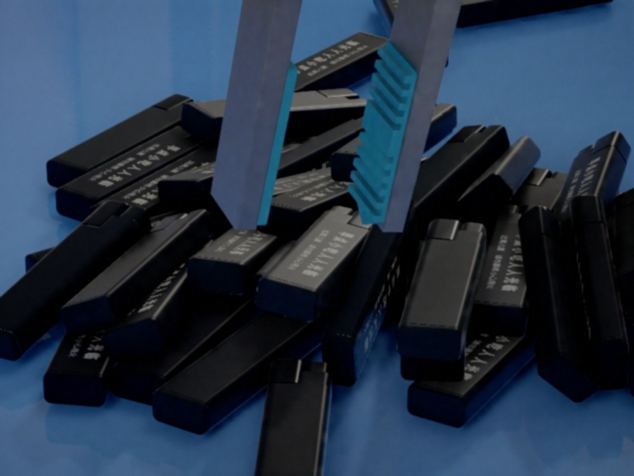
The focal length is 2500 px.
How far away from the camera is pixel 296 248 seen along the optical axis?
81.3cm

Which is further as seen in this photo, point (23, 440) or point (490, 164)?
point (490, 164)

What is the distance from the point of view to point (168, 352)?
2.621ft

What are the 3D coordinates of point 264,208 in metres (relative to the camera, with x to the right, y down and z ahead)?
(-0.014, -0.008, 0.672)

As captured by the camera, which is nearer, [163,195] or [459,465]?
[459,465]

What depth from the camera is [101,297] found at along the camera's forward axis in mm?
796

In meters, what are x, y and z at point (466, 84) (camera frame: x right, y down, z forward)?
(0.061, -0.063, 1.027)

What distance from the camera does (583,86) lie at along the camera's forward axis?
3.366 ft

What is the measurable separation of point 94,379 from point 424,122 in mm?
165

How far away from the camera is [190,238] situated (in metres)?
0.844

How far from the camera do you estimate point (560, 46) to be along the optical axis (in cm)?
106.4

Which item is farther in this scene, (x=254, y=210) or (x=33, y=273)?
(x=33, y=273)

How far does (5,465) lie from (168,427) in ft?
0.176

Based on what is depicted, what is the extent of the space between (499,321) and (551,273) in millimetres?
24

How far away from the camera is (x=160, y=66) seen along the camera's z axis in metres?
1.044

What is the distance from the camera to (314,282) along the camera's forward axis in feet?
2.593

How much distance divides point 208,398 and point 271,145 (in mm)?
135
